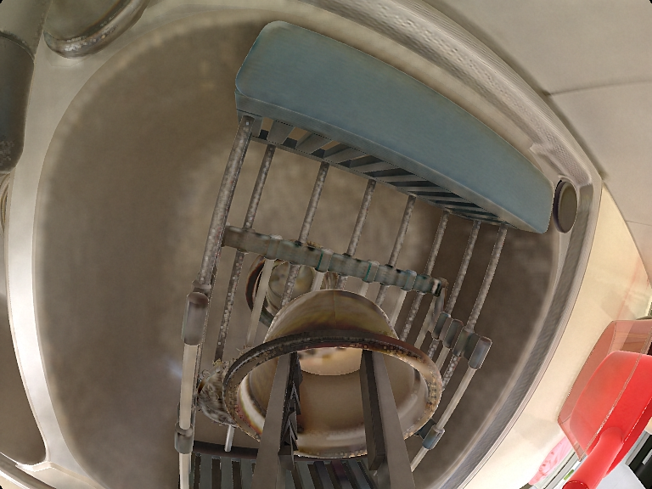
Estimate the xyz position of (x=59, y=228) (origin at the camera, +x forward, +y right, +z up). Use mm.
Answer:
(87, -124, 7)

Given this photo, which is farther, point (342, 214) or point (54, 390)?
point (342, 214)

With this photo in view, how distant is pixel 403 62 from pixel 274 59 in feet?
0.19

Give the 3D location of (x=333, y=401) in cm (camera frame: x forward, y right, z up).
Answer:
(12.1, 0.4, -7.6)

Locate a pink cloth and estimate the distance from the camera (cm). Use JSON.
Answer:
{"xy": [564, 446], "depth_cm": 30.2}

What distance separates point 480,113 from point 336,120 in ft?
0.28

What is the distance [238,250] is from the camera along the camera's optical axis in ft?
0.57

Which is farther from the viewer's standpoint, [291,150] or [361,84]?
[291,150]

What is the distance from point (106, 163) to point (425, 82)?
0.551ft

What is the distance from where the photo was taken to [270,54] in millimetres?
85

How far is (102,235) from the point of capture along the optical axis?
0.13 m

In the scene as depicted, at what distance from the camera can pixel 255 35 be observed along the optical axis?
0.314ft

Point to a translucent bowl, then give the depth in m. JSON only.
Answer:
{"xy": [604, 391], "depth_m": 0.167}

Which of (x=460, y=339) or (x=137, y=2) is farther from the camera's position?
(x=460, y=339)

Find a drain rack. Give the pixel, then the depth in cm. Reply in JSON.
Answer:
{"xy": [481, 179], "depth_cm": 12.0}

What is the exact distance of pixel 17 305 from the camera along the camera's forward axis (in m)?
0.07

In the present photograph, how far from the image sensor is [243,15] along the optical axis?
3.25 inches

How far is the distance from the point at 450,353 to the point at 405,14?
0.907ft

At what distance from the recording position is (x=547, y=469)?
30.1 centimetres

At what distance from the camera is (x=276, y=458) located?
0.211 ft
